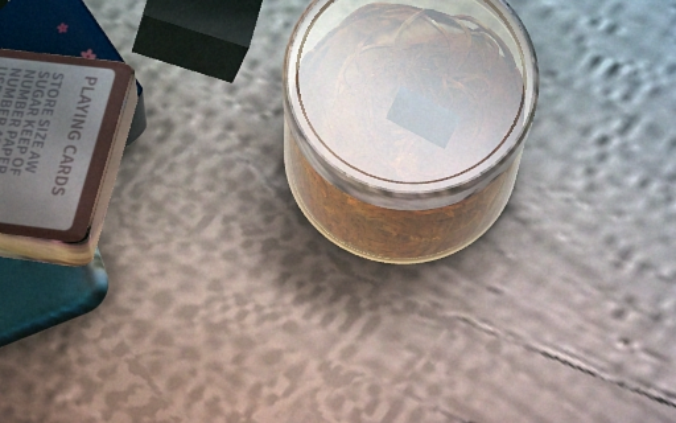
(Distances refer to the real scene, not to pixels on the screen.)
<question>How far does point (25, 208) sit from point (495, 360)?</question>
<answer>About 0.162 meters.</answer>
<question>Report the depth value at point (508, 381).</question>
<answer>About 0.828 meters.</answer>
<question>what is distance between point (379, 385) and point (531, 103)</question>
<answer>About 0.107 meters.</answer>
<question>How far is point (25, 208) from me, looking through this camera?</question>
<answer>About 0.774 meters.</answer>
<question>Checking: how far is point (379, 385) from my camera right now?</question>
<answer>About 0.826 meters.</answer>
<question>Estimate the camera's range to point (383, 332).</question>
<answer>About 0.832 meters.</answer>
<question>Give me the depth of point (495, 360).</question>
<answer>About 0.830 meters.</answer>
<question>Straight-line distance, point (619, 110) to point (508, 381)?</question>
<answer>About 0.102 meters.</answer>
